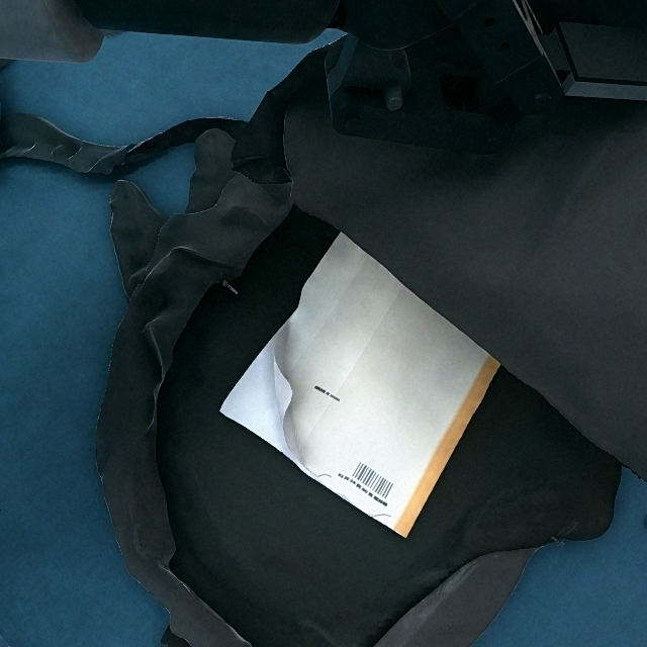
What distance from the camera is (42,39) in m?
0.086

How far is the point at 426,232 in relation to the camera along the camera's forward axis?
0.206 meters

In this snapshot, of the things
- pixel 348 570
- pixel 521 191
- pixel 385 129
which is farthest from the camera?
pixel 348 570

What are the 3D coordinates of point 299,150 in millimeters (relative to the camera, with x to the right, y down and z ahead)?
(-11, -78, 227)

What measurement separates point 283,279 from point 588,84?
25.8cm

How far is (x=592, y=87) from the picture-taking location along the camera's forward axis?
0.477ft

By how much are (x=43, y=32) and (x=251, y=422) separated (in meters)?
0.284

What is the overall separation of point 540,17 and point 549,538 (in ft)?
0.993

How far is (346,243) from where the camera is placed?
14.60 inches

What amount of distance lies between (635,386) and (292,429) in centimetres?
20.7

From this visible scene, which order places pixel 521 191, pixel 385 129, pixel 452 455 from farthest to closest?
pixel 452 455 → pixel 521 191 → pixel 385 129

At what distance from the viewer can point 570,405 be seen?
219 mm

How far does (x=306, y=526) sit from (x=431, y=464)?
0.301 ft

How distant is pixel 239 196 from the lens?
1.200ft

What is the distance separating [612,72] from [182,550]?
0.341m

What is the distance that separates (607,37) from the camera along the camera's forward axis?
5.91 inches

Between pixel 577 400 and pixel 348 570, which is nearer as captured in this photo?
pixel 577 400

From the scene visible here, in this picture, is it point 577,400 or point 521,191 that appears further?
point 577,400

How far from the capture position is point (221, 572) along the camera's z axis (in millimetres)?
327

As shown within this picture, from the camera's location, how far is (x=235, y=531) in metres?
0.330

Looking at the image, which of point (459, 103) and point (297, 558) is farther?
point (297, 558)

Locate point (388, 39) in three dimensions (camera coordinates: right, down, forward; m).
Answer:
(0.016, -0.070, 0.125)

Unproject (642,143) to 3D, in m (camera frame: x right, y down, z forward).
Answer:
(0.111, -0.063, 0.176)
